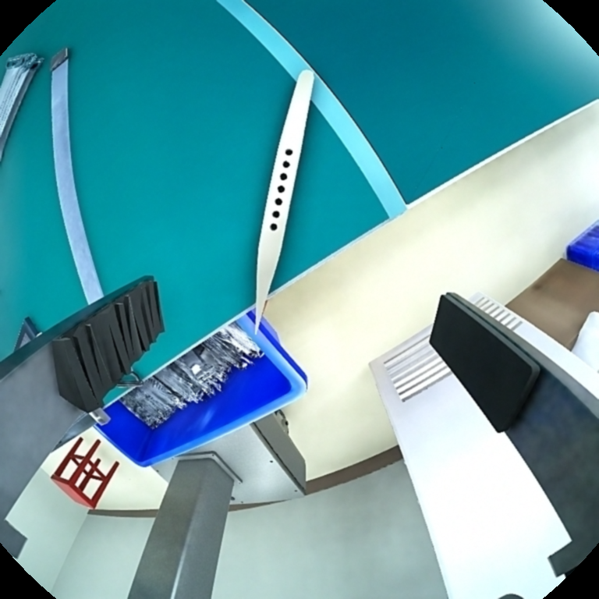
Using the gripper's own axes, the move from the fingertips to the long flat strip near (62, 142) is 14 centimetres left, 9 centimetres up and 4 centimetres forward.
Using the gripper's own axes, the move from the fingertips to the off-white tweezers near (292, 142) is 0 centimetres left, 6 centimetres up and 4 centimetres forward.
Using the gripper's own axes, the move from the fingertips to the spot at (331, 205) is 1 centimetre right, 3 centimetres up and 4 centimetres forward.
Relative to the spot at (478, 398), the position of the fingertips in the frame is higher.
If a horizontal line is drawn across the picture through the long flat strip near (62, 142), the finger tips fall below it.
